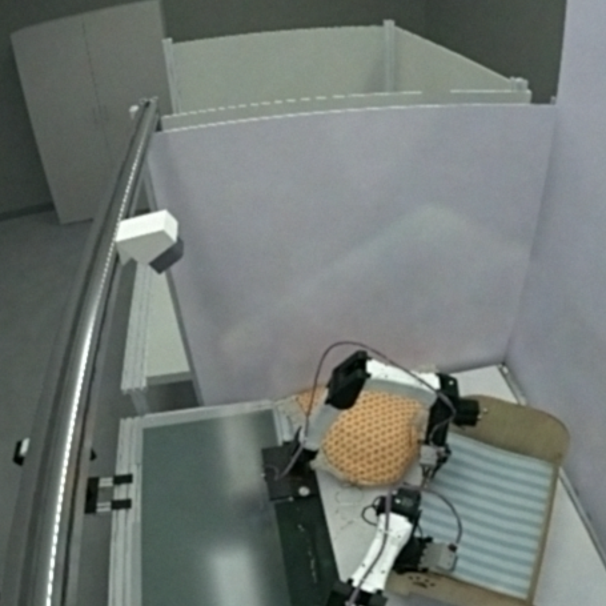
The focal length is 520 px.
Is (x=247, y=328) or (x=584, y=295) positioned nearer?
(x=584, y=295)

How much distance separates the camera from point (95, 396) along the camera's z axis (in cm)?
43.7

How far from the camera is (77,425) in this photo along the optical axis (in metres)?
0.380

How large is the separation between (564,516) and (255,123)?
1328mm

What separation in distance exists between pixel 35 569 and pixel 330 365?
1.391 m

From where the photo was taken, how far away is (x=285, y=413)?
64.97 inches

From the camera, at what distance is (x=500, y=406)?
4.298 feet

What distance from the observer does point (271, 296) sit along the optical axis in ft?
4.759

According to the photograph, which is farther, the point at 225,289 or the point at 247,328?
the point at 247,328

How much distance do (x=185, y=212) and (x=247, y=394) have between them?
2.223ft

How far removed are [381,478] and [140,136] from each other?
1.072 meters

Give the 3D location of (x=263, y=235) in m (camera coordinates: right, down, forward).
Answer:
(-0.102, -0.173, 1.329)

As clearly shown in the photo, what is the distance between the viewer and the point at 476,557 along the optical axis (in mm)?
1114

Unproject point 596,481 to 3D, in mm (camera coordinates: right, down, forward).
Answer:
(818, 490, 1245)

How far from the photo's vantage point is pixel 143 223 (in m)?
0.614

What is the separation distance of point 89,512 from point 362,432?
834mm

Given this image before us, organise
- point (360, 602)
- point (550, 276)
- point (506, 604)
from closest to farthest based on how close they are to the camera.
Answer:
point (360, 602) → point (506, 604) → point (550, 276)

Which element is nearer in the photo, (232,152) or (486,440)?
(232,152)

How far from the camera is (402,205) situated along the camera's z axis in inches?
52.74

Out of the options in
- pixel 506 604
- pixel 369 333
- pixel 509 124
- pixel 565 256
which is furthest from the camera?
pixel 369 333

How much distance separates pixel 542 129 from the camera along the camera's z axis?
1.254 m

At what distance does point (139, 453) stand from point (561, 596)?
4.237 ft

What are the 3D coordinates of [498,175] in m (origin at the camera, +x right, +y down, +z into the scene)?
(0.529, -0.346, 1.323)
